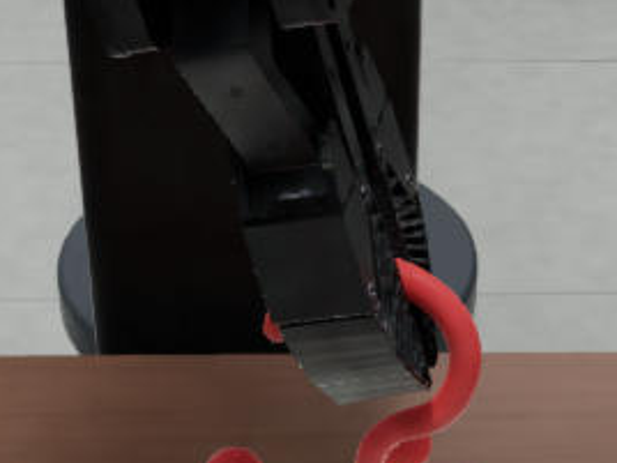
(1) How much distance separates the camera from point (217, 459)? Answer in a sentence.
Solution: From the viewpoint of this photo, point (217, 459) is 0.55 m away.
(2) how far is point (606, 305) from point (217, 459) in real life
Answer in a sentence.
Solution: The segment joining point (217, 459) and point (606, 305) has a length of 1.59 m.
(3) depth of point (93, 192)
Tell me briefly.
Solution: The depth at point (93, 192) is 0.78 m.
(4) I want to know how far point (606, 305) is from the camera. Answer in a sentence.
Solution: From the viewpoint of this photo, point (606, 305) is 2.09 m away.
